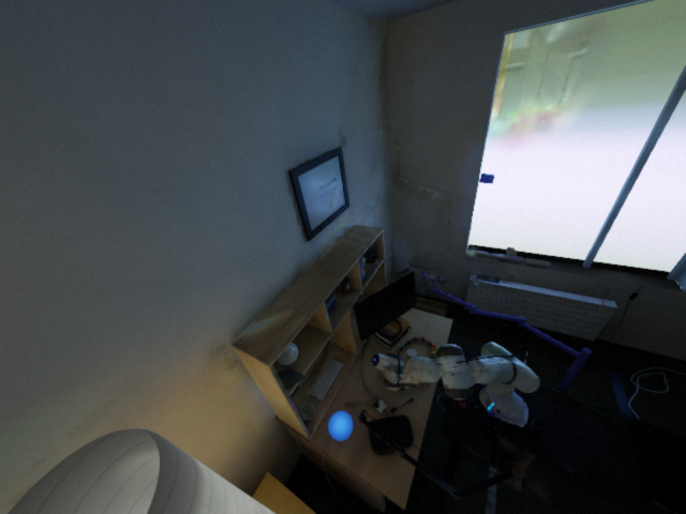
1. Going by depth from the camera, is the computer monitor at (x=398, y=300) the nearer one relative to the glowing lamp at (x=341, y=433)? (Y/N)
N
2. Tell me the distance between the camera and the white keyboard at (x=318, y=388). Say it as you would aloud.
one hundred fifty-nine centimetres
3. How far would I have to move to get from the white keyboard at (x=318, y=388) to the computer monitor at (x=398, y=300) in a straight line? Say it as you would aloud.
eighty-one centimetres
